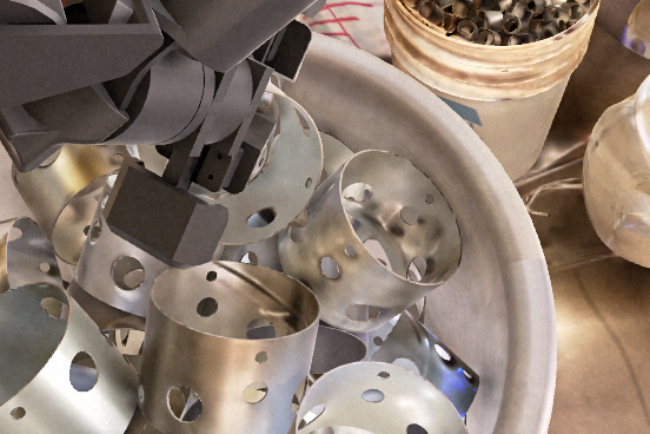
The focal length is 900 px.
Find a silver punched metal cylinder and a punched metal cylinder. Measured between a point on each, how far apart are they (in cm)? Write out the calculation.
Silver punched metal cylinder: at (283, 178), depth ~ 61.9 cm
Punched metal cylinder: at (371, 166), depth ~ 63.1 cm
Gap in the image plane ~ 6.2 cm
Depth gap = 63.1 - 61.9 = 1.2 cm
Straight-line distance = sqrt(gap in the image plane**2 + depth gap**2) = sqrt(6.2**2 + 1.2**2) = 6.3 cm
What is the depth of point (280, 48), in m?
0.477
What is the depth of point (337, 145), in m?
0.707
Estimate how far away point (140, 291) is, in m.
0.591
